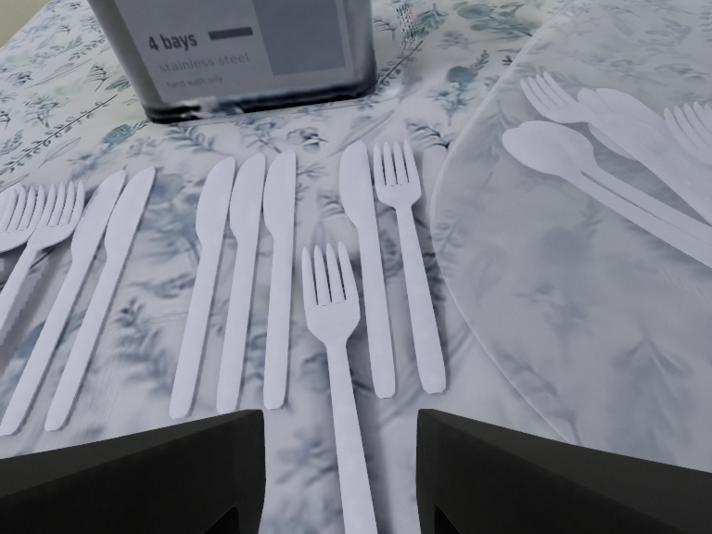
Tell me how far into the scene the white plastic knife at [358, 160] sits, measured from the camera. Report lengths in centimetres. About 26.1 cm
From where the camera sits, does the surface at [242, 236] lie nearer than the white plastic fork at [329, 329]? Nope
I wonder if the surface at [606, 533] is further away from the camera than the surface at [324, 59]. Nope
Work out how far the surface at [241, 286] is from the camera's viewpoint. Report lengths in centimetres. About 20.9 cm
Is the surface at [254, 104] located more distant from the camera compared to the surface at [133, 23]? Yep
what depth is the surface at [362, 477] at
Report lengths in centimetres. About 14.5 cm
